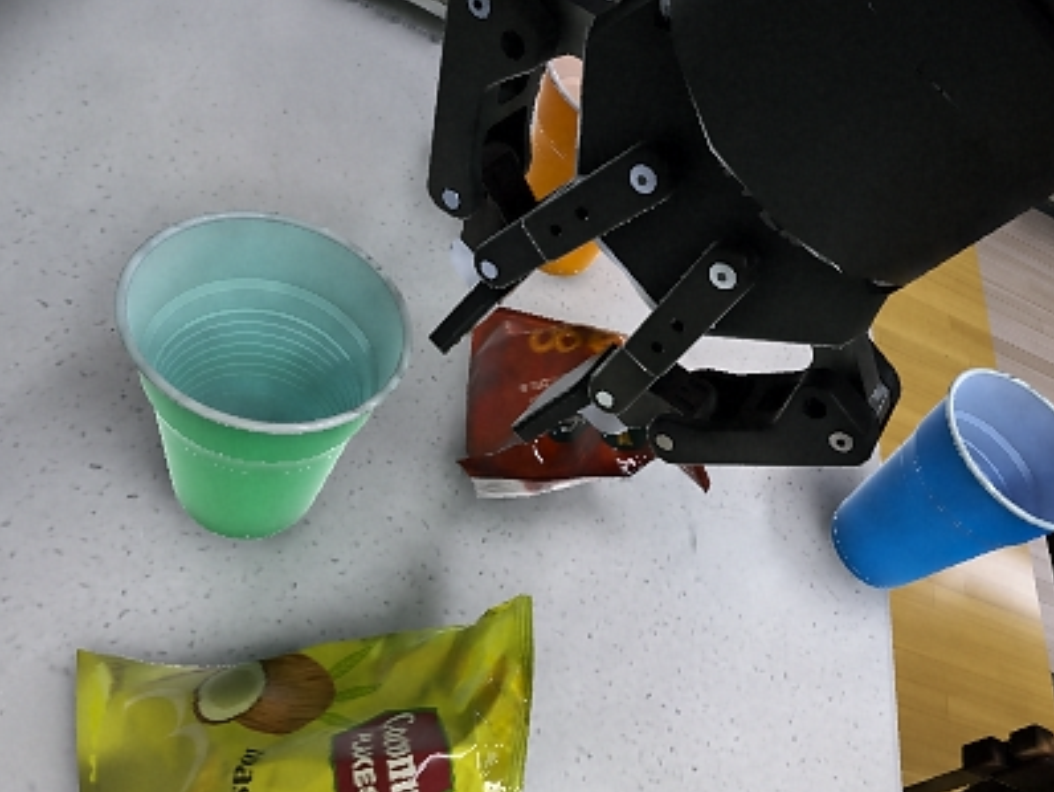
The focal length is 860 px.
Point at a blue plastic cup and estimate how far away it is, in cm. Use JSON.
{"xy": [986, 451], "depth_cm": 47.5}
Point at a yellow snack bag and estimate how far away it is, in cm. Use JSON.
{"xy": [366, 790], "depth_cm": 26.6}
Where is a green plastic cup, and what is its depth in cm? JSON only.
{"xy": [237, 374], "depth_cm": 36.1}
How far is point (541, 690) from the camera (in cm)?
38.3
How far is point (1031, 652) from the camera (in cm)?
176.4
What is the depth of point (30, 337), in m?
0.37
